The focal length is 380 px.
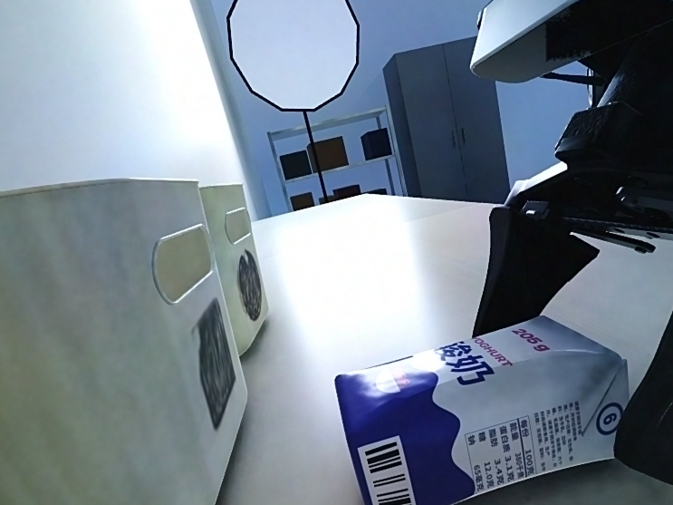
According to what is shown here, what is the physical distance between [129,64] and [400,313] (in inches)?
37.63

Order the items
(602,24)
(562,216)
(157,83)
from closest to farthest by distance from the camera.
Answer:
(602,24) → (562,216) → (157,83)

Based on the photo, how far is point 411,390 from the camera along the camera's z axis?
13.2 centimetres

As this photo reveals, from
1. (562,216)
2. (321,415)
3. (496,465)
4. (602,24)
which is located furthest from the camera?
(321,415)

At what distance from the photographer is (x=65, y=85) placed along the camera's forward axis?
0.611 meters

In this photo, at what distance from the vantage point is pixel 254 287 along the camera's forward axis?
0.369 metres

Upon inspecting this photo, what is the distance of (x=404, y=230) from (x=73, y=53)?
65.6 centimetres

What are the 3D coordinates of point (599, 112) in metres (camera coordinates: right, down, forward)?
(0.091, -0.048, 0.129)

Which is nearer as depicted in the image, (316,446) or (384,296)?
(316,446)

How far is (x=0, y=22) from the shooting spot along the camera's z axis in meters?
0.498

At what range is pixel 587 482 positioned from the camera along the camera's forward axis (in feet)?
0.437

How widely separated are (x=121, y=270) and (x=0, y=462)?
0.203ft

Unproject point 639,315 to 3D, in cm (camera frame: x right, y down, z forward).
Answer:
(19.3, 4.0, 23.3)

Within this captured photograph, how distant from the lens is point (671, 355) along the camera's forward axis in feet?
0.323

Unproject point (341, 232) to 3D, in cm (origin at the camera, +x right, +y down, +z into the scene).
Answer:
(1.5, -4.6, 90.8)

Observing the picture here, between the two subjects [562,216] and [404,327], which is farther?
[404,327]

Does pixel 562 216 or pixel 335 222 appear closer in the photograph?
pixel 562 216

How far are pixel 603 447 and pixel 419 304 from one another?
0.700 feet

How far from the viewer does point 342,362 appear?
27.0 cm

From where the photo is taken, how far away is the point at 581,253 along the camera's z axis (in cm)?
18.6

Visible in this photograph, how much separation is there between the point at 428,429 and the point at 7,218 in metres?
0.138

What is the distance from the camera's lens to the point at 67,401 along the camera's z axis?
114 millimetres

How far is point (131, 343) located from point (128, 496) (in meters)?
0.051
